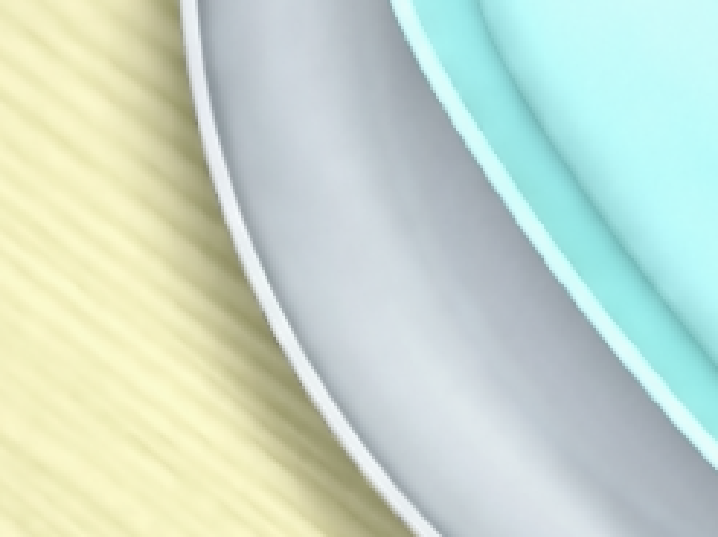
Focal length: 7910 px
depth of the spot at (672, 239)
Relative to the camera, the spot at (672, 239) sits at a depth of 1164 mm.
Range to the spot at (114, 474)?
The spot at (114, 474) sits 1164 mm from the camera.
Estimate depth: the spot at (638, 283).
The spot at (638, 283) appears at a camera distance of 1157 mm.
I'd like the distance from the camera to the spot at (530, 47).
The z-distance from the camera to the spot at (530, 47) is 1170 mm.
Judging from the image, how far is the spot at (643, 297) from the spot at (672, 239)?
A straight line from the spot at (643, 297) to the spot at (672, 239) would be 14 mm long.
